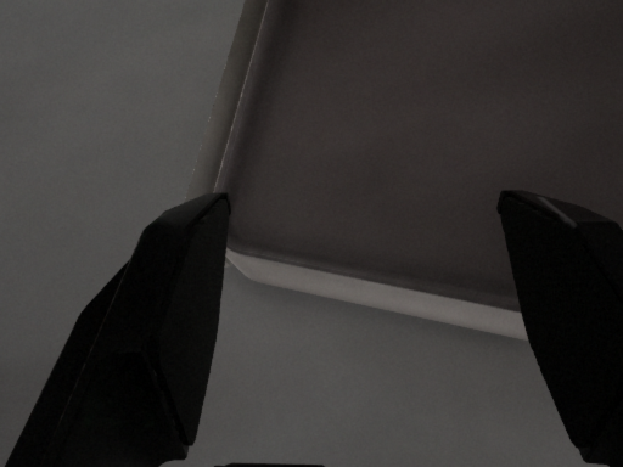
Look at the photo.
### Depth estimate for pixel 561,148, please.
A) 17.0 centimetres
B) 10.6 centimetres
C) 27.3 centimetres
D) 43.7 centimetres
A)

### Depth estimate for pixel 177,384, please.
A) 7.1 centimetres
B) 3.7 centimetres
A)

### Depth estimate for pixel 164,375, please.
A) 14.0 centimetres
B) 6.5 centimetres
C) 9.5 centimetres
B)

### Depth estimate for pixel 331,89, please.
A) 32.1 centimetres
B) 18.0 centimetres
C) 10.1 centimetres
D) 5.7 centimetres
B)

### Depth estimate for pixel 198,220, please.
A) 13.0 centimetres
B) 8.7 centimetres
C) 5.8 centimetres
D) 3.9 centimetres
B)

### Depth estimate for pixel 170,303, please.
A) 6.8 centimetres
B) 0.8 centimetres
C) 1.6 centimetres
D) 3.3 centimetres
A)

